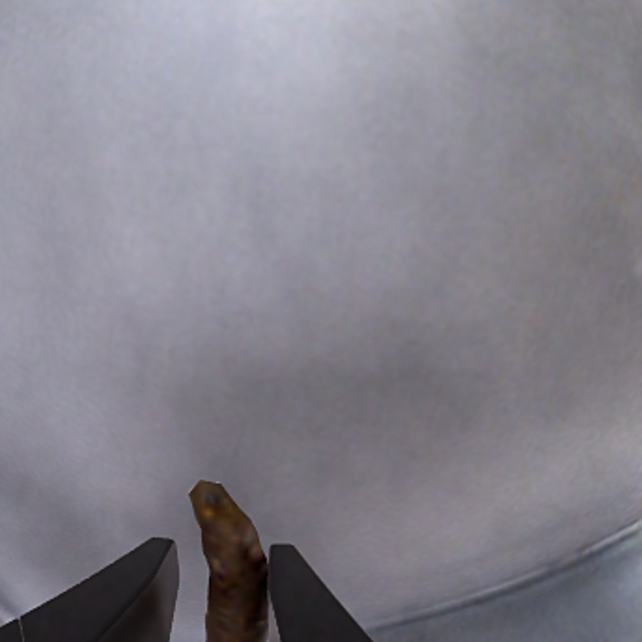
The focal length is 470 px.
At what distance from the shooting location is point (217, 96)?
0.258ft

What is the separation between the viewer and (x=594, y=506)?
0.377 ft

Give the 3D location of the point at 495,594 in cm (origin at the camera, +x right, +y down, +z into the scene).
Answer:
(5.6, 8.9, 12.7)

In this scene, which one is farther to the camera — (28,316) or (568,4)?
(28,316)

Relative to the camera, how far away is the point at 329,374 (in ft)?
0.325

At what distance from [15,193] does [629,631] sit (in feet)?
0.665

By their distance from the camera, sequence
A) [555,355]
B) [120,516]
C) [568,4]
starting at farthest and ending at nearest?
[120,516] → [555,355] → [568,4]

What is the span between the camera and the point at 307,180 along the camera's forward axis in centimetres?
8.4

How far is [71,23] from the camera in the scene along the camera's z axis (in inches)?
2.85

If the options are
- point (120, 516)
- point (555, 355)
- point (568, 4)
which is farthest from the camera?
point (120, 516)

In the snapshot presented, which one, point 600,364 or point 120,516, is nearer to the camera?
point 600,364

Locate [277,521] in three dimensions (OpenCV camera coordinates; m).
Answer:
(-0.011, 0.054, 0.116)

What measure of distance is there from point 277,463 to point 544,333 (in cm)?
6.7

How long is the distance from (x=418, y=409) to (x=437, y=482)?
0.076ft

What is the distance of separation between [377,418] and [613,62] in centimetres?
9.2

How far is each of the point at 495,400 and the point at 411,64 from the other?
0.073m

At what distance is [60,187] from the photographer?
0.086 m

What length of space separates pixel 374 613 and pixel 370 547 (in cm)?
3.5

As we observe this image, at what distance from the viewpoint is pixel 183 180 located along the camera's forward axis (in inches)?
3.34

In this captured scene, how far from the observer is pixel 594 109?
0.077 m

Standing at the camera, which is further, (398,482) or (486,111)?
(398,482)

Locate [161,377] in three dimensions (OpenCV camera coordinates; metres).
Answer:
(-0.036, 0.014, 0.101)

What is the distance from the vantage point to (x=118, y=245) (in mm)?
90
